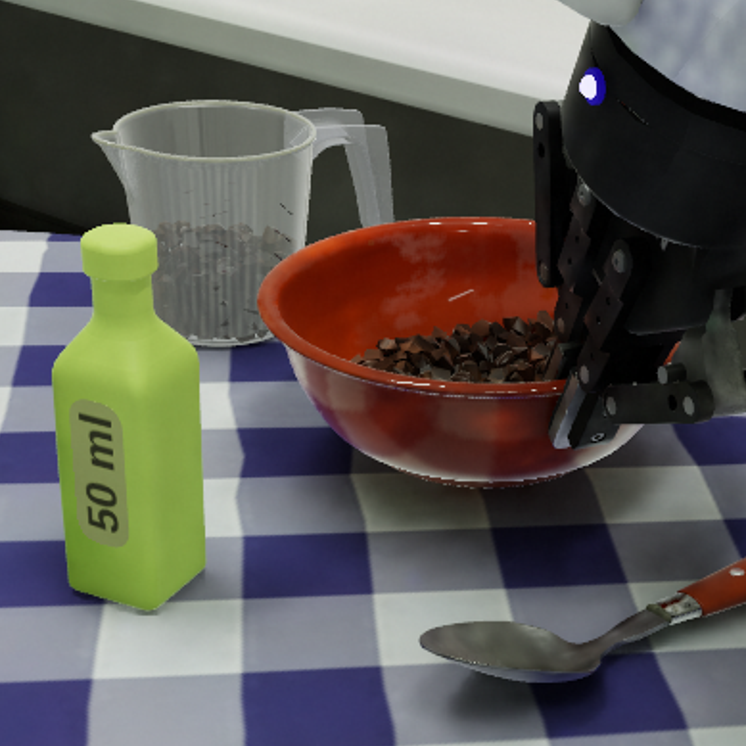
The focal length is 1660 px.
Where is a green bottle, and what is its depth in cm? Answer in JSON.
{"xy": [119, 534], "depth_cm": 51.6}
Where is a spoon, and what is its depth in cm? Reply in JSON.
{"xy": [514, 662], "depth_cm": 51.0}
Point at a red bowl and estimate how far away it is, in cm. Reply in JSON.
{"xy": [430, 277], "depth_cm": 67.0}
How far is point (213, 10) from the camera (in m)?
1.192
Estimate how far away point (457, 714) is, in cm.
49.2
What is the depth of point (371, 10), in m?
1.225
